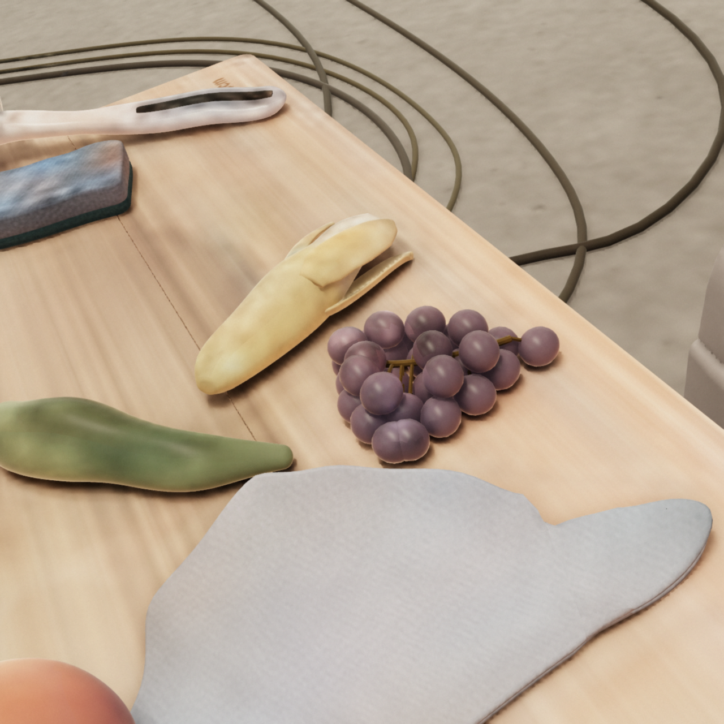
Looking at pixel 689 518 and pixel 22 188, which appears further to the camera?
pixel 22 188

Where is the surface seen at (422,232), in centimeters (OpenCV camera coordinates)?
(3.1, -6.6, 52.3)

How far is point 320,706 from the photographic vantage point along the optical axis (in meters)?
0.315

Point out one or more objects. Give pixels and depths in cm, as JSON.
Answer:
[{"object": "blue sponge", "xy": [92, 186], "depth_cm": 59.5}, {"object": "yellow half peeled banana", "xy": [335, 260], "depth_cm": 46.7}, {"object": "grey cloth", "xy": [427, 552], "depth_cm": 34.9}, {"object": "white brush", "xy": [155, 110], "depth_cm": 67.0}]

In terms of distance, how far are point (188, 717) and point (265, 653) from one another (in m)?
0.031

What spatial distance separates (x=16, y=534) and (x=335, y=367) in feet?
0.478

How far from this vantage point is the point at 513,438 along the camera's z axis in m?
0.395

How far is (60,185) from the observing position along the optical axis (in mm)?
606

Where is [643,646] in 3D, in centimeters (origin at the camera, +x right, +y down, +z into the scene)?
(8.7, 8.7, 31.4)

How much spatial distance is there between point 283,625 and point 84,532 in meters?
0.106

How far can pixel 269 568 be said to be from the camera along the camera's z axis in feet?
1.182

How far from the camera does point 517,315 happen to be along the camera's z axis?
0.454 meters

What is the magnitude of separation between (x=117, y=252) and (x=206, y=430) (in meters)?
0.177

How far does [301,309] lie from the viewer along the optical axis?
0.454 meters

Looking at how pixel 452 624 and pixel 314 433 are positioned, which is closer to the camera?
pixel 452 624

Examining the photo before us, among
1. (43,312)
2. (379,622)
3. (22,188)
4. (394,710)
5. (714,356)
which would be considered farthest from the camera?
(714,356)

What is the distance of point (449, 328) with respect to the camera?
0.416m

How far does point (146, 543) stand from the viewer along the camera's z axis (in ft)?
1.285
